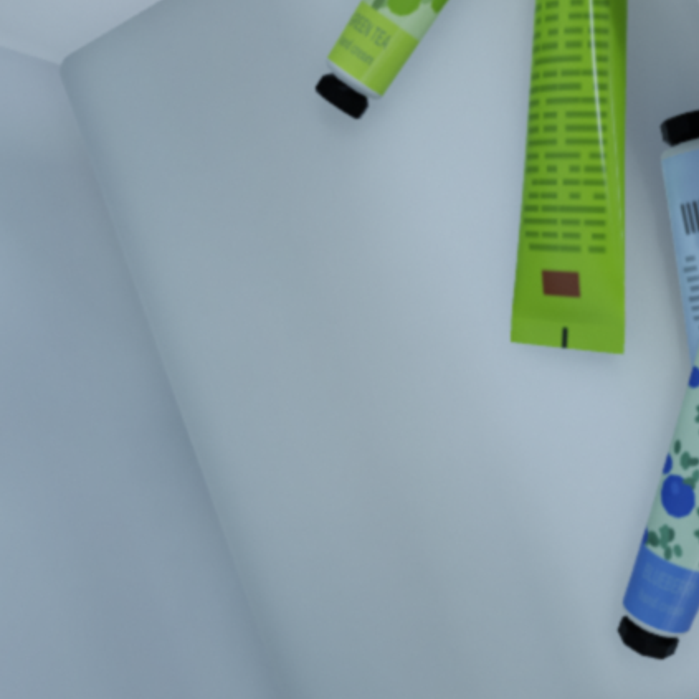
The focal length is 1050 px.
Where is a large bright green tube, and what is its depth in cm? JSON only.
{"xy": [572, 45], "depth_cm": 33.6}
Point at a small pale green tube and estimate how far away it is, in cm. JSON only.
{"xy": [389, 33], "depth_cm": 36.2}
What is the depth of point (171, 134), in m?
0.419
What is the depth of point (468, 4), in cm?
37.3
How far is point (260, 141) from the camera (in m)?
0.406
